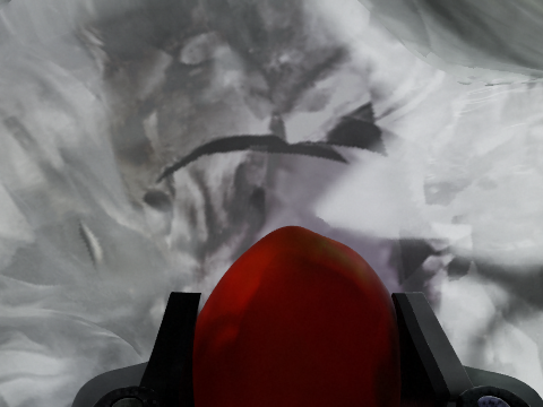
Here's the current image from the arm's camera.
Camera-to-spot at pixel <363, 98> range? 13.8 centimeters
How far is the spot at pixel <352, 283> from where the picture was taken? 12.3 centimeters
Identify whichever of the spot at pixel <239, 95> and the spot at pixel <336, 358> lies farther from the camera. the spot at pixel <239, 95>
